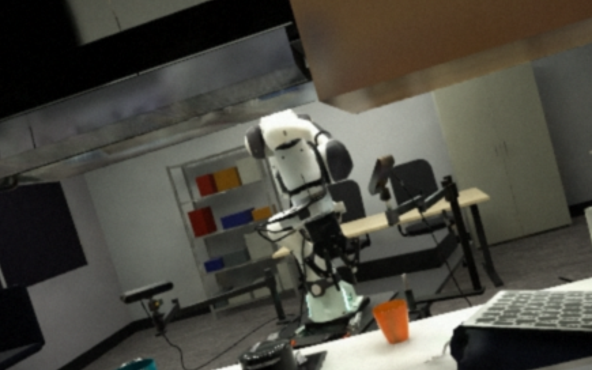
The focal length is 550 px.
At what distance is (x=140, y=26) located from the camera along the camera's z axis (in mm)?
704

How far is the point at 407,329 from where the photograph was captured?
117.3 centimetres

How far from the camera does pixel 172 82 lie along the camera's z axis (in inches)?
27.32

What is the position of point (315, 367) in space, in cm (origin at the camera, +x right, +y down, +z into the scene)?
(4.2, 39.6, 116.9)

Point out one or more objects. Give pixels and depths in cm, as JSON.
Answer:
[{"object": "orange cup", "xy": [398, 325], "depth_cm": 115.8}]

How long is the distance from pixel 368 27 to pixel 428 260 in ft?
5.848

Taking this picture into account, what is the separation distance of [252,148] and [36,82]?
2.879ft

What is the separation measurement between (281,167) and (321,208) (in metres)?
0.128

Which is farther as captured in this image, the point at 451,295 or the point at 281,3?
the point at 451,295

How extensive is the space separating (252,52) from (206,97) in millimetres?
83

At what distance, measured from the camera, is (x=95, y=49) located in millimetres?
745

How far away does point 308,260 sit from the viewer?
1242 mm

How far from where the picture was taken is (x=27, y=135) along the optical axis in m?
0.739

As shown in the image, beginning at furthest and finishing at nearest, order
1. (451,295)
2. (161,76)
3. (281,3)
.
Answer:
(451,295), (281,3), (161,76)

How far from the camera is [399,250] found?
7.952 feet

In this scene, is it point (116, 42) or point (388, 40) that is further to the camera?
point (116, 42)

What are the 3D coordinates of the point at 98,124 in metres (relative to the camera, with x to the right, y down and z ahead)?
(-0.246, -0.075, 0.718)

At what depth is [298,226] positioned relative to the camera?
1.322 metres
